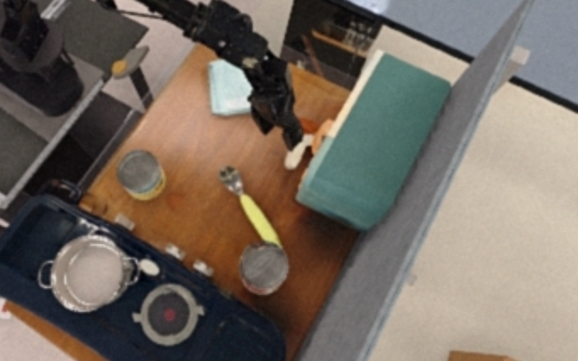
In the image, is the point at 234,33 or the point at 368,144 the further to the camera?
the point at 368,144

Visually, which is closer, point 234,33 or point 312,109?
point 234,33

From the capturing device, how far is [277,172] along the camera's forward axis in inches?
27.81

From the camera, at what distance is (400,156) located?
1.863 feet

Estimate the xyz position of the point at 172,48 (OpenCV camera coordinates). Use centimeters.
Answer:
(-44.1, -49.5, 155.2)

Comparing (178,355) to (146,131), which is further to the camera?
(146,131)

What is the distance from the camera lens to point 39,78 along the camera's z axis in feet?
2.323

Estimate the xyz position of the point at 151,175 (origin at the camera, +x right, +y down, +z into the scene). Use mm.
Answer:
(-210, -9, 631)

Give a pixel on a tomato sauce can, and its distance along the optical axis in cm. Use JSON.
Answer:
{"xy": [265, 270], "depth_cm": 57.6}

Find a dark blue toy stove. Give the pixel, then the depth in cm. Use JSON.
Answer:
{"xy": [182, 326], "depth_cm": 57.4}

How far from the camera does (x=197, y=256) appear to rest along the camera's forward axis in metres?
0.650

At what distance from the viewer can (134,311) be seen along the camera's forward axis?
57.8 centimetres

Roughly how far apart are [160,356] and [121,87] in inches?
46.01

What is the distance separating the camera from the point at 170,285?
588 mm

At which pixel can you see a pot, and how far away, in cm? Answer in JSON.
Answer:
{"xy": [77, 283], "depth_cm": 56.9}

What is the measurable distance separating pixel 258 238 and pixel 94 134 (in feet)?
2.659

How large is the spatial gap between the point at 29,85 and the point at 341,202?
1.877 ft

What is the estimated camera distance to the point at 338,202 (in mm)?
582

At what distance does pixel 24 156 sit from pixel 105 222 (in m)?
0.249

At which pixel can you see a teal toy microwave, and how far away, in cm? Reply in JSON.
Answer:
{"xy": [361, 187], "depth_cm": 55.5}

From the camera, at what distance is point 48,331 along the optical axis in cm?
59.5
